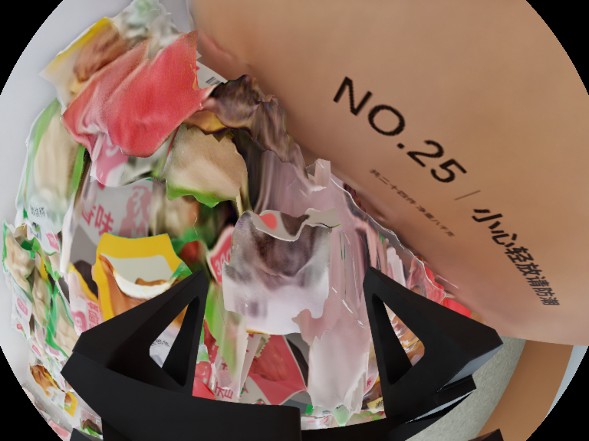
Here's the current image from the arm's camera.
Distance from the claw tips to the translucent packet at x=258, y=289 is estimated at 40mm.
Looking at point x=167, y=258 and the red packet at x=143, y=110, the one closer to the robot's fingers is point x=167, y=258.
Relative to the jaws, the side-to-side position of point x=143, y=236 is 104mm left.
In the gripper's forward direction, the gap from the tips to point x=143, y=236 measures 30mm.
